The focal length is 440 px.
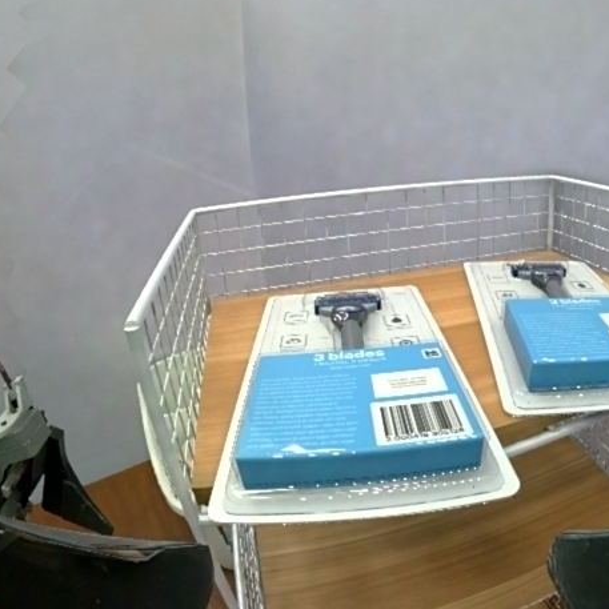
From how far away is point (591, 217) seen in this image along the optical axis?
12.48 inches

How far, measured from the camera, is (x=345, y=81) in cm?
50.6

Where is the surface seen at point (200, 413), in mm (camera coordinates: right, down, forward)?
(-47, 49, 191)

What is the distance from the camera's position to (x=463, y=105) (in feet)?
1.26

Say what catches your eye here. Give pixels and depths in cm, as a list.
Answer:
- white wire shelf [137, 341]: 11.7 cm
- razor blister pack [539, 356]: 16.2 cm

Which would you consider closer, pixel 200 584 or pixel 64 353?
pixel 200 584

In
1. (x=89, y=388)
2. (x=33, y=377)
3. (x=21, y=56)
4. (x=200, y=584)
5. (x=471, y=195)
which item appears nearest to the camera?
(x=200, y=584)

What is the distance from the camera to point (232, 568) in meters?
0.53

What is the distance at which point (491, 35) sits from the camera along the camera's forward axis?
0.33 metres

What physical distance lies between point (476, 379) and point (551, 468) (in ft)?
0.69

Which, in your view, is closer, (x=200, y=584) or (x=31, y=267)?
(x=200, y=584)

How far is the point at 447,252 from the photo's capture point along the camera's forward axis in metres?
0.47

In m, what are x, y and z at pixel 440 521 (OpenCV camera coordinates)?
(0.099, 0.168, 0.298)

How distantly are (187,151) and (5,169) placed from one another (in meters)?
0.30

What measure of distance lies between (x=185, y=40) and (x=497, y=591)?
31.40 inches

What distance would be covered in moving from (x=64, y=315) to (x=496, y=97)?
674mm

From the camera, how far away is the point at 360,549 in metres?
0.29

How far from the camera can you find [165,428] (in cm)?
12.9
